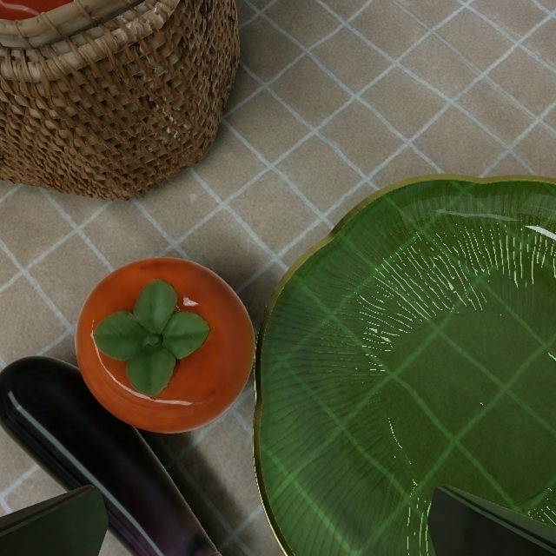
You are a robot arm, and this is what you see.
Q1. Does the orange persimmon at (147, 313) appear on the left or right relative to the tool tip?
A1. Left.

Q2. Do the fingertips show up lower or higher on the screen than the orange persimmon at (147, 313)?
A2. Lower.

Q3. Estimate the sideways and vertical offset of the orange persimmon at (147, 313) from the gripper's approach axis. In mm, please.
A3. 58 millimetres to the left, 32 millimetres down.

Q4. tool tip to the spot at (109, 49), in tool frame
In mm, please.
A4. 64 millimetres to the left, 76 millimetres up, 144 millimetres forward.

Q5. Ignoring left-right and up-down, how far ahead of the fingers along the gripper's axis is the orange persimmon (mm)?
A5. About 120 millimetres.

